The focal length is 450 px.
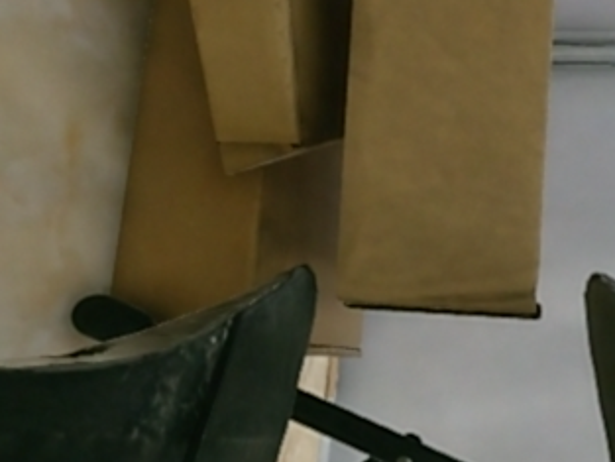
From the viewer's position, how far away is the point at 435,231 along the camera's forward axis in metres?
0.133

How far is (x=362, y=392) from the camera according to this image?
0.479 meters

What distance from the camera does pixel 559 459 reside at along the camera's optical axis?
1.237ft

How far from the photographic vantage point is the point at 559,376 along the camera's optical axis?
0.401 m

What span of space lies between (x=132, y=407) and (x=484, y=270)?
9.3 centimetres

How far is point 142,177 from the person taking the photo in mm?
236

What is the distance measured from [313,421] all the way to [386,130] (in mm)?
109

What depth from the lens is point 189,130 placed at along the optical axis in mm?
234

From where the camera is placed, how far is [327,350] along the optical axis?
286 millimetres

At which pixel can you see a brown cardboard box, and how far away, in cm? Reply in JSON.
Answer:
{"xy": [456, 91], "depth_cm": 13.8}

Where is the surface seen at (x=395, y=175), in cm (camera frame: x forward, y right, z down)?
(13.9, 3.0, -1.5)

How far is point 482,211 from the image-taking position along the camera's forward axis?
5.10 inches

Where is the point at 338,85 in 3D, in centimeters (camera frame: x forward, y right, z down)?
(21.3, 2.1, -6.0)
